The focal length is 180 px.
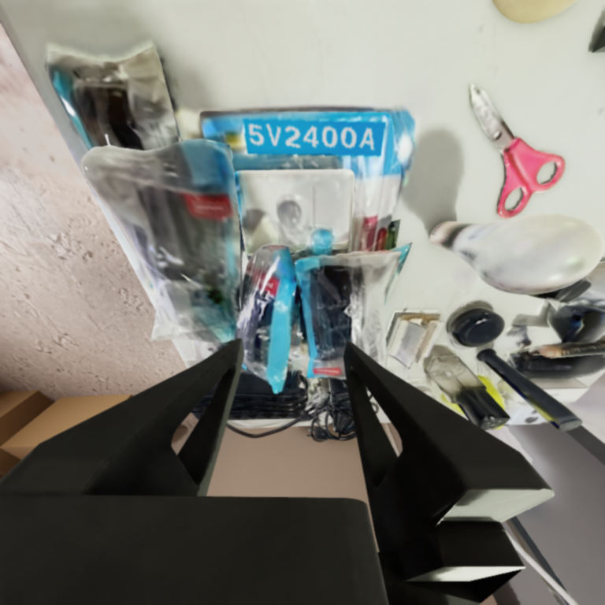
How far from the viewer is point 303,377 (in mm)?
289

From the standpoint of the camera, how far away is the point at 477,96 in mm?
147

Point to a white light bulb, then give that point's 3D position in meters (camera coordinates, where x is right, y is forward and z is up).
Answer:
[497, 260], at (0.131, 0.121, 0.028)

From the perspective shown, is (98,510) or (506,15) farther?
(506,15)

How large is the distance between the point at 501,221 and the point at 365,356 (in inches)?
5.95

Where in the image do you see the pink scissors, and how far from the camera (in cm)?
[520, 176], 17.2 cm

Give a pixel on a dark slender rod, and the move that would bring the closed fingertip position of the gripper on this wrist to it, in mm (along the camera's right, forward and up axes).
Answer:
(525, 391), offset (287, 115, -84)

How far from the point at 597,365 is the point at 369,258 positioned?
409mm

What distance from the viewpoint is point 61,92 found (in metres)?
0.133

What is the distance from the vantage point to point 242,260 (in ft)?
0.694

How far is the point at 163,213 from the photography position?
0.128m

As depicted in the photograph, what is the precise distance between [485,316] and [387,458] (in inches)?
9.98

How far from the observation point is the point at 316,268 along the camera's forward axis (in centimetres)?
16.7

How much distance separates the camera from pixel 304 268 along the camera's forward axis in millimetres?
169

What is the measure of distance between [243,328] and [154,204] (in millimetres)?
117

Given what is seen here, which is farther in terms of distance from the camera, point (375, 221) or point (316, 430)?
point (316, 430)

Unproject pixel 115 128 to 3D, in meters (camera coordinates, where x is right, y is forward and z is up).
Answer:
(-0.135, 0.131, 0.126)

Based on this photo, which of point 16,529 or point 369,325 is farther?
point 369,325

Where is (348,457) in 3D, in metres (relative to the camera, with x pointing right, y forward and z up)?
(0.372, 1.462, -1.249)

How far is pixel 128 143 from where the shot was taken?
13.5 centimetres
